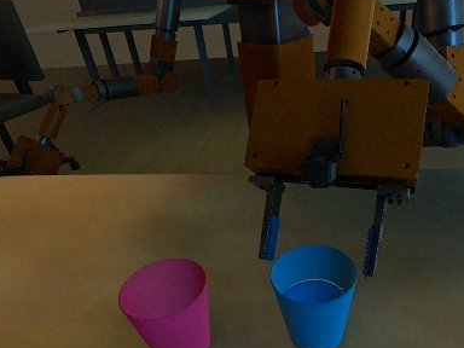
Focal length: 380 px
Set the gripper width for the blue cup at column 311, row 296: how wide is it?
=> ~70 mm
What is the longest measurement of the blue cup at column 311, row 296?
=> ~99 mm
How far is the pink cup at column 173, row 296 from the blue cup at column 311, row 296?
=> ~140 mm
